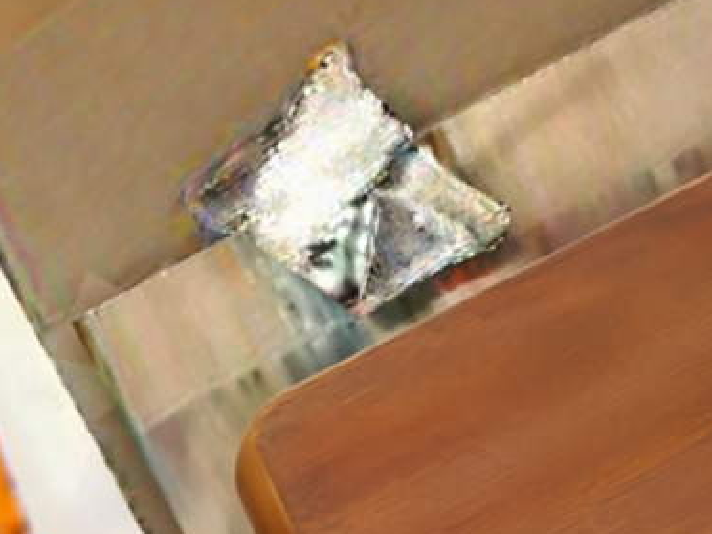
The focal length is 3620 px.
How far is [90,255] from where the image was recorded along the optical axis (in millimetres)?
803

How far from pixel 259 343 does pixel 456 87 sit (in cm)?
7.3

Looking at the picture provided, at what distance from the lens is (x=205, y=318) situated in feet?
2.646

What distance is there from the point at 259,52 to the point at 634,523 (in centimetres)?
13.9

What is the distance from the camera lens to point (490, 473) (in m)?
0.757

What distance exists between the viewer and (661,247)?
0.786 metres

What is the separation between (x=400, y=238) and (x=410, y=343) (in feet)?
0.081

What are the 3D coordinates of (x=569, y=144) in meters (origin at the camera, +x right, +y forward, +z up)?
(0.048, 0.809, 0.027)

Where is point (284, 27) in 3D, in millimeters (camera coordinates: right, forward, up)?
(-16, 790, 52)

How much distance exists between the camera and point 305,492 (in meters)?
0.773

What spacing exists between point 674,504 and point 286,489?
90 millimetres

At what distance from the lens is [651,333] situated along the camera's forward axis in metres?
0.768

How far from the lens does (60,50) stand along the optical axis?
783mm

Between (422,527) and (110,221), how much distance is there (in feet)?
0.344

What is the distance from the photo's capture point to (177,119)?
2.605 feet

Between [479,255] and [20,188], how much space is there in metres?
0.105

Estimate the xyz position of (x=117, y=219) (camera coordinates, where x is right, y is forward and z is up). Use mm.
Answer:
(-53, 801, 11)

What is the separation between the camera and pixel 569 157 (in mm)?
811
